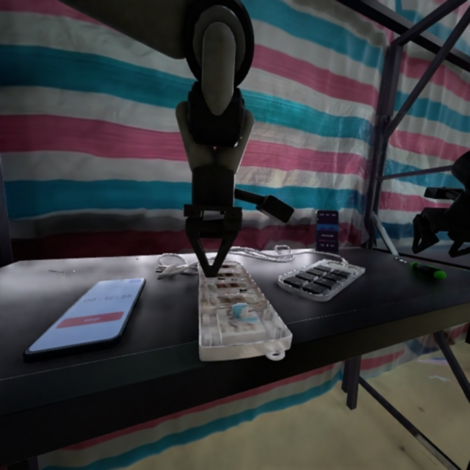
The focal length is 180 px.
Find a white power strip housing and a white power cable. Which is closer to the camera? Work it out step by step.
White power strip housing: pixel (230, 335), depth ≈ 18.3 cm
White power cable: pixel (283, 261), depth ≈ 48.4 cm
Depths: 18.3 < 48.4
Answer: white power strip housing
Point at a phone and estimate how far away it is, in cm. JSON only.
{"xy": [106, 320], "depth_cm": 20.3}
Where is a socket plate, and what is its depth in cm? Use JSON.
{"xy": [321, 284], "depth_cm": 33.3}
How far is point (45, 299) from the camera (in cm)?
25.8
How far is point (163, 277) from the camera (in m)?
0.337
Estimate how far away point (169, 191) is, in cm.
48.4
